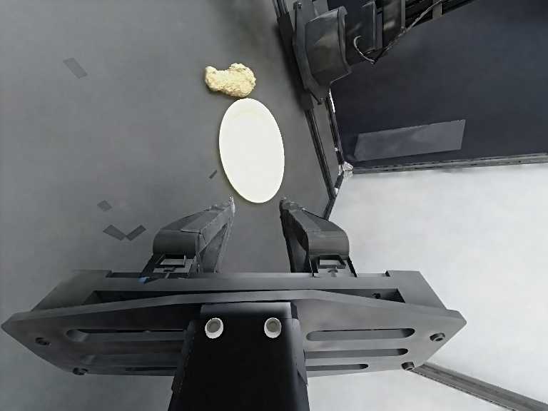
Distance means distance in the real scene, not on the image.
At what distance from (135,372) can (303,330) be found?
76mm

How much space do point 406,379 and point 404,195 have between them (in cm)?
49.3

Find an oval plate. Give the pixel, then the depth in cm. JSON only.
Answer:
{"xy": [247, 155], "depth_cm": 36.2}

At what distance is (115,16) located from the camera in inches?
7.91

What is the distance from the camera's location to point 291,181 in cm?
49.6

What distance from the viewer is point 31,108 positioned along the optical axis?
0.158m

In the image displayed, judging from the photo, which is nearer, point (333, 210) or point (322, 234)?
point (322, 234)

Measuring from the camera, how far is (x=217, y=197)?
1.015 feet

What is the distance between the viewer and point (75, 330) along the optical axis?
69mm

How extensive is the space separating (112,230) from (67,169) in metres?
0.064

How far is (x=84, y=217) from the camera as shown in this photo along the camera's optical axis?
18.5 cm

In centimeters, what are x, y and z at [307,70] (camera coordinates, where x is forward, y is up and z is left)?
(45.1, 29.5, -7.3)

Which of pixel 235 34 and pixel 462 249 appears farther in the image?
pixel 462 249

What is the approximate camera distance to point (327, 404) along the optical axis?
37.7cm

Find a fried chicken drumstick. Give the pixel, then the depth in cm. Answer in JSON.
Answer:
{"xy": [227, 80], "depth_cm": 29.3}

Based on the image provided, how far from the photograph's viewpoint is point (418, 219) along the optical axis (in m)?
0.585

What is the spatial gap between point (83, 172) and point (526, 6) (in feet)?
2.908

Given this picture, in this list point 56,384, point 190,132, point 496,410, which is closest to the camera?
point 56,384

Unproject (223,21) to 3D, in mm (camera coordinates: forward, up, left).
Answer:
(312, 279, 76)
